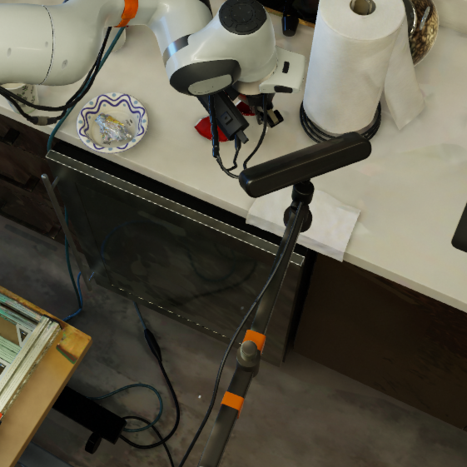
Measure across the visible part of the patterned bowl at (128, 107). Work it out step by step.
Physical size ≈ 14.9 cm
Edges: (76, 123), (148, 123)
Size in the image = 148 − 76 = 72 px
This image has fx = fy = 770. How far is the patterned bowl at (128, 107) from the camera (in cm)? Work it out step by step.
Distance from the camera = focal length × physical size / size in the image = 770 × 14.9 / 72 = 159.3 cm
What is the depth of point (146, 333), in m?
2.32
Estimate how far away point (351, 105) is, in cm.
146.9
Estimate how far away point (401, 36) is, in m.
1.37
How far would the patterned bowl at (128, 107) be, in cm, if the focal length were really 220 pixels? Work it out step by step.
Distance from the camera = focal length × physical size / size in the image = 220 × 14.9 / 72 = 45.5 cm
